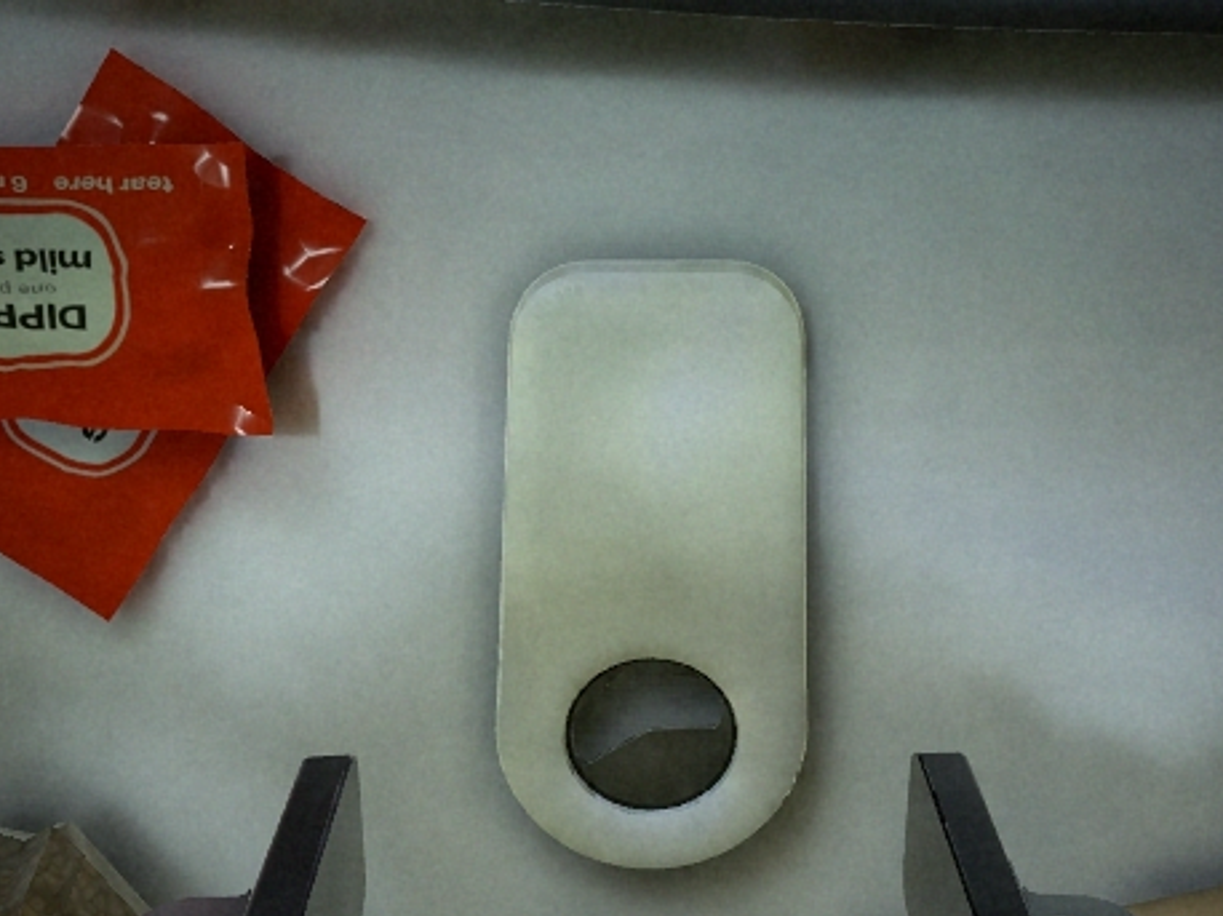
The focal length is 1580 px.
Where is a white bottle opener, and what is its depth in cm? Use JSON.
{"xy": [692, 409], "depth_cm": 23.6}
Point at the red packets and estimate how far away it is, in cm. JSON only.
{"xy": [33, 268], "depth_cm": 22.6}
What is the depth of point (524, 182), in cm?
23.2
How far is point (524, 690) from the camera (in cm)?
25.3
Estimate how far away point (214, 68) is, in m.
0.227
